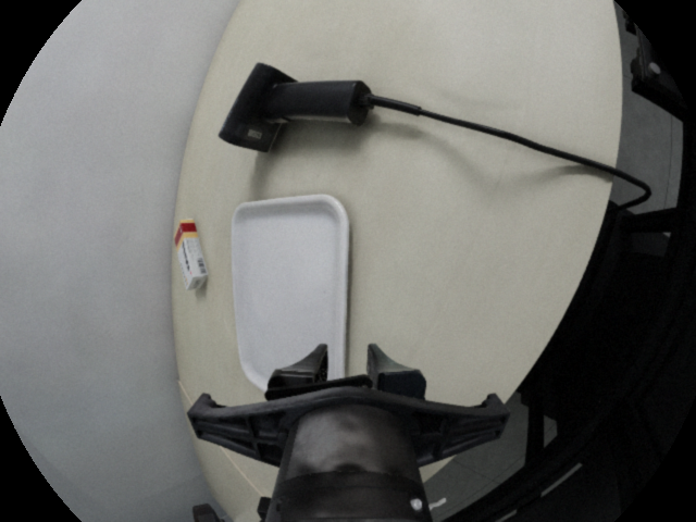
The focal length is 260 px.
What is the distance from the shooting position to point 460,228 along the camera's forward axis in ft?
0.557

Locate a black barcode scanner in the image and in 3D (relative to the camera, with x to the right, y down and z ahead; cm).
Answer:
(256, 129), at (-9.9, -14.1, 23.9)

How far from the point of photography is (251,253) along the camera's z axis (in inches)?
12.43

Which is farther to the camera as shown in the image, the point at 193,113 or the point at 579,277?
the point at 193,113

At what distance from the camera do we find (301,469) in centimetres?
6.3

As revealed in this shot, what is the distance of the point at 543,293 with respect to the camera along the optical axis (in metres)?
0.137

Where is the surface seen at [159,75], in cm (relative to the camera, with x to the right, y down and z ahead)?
(-40.2, -39.5, 33.9)

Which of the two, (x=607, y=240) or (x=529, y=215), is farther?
(x=607, y=240)

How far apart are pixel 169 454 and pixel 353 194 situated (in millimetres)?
1369

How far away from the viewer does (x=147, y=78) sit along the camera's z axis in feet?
1.059

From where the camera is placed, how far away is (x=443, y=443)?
0.097 metres

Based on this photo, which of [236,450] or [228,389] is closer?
[236,450]

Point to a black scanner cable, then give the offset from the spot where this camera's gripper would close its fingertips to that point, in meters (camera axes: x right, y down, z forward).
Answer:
(587, 162), offset (0.153, -0.136, -0.085)

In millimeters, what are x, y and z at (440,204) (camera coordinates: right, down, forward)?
(68, -41, 177)

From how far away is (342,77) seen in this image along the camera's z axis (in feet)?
0.705

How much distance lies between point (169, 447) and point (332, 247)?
126.0 centimetres

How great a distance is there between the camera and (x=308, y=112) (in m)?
0.201

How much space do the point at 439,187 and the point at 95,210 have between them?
0.641 meters

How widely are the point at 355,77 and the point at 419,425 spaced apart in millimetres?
277
